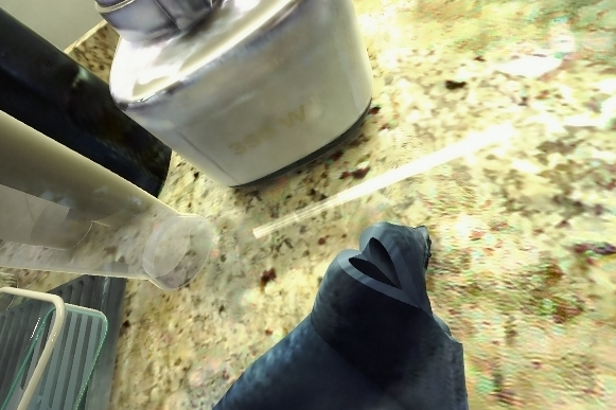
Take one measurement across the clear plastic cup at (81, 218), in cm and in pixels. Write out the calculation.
Physical size ~ 8.3 cm
Edge pixels: (54, 271), (107, 169)
Apparent size = sqrt((107 - 54)**2 + (271 - 169)**2) = 115 px
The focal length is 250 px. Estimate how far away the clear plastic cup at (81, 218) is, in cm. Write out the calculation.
Distance from the camera = focal length * physical size / apparent size = 250 * 8.3 / 115 = 18.0 cm
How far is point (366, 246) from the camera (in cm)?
13.5
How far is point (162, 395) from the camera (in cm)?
22.7
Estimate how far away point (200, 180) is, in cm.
31.9
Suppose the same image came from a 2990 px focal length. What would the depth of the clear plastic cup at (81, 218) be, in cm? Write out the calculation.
Distance from the camera = focal length * physical size / apparent size = 2990 * 8.3 / 115 = 215.8 cm
